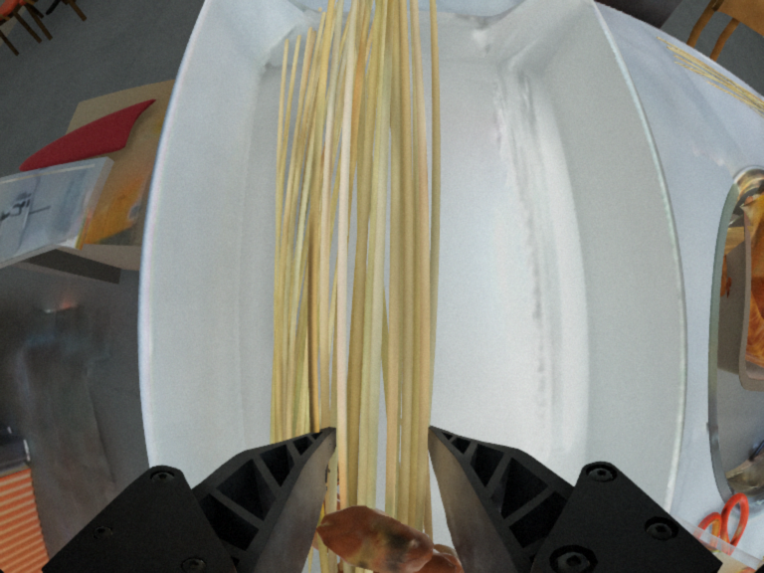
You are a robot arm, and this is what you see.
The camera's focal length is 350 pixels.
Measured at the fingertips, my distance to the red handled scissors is 33.0 cm.
